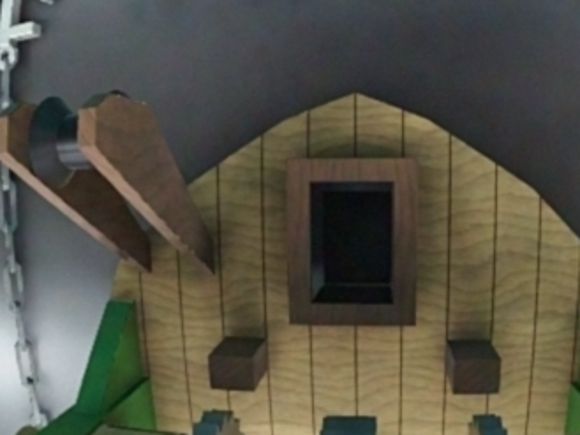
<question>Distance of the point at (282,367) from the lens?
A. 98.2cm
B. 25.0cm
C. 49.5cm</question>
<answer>B. 25.0cm</answer>
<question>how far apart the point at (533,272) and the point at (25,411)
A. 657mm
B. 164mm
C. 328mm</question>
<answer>C. 328mm</answer>
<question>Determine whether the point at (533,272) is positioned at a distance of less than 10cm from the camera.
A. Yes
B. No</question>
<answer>B. No</answer>
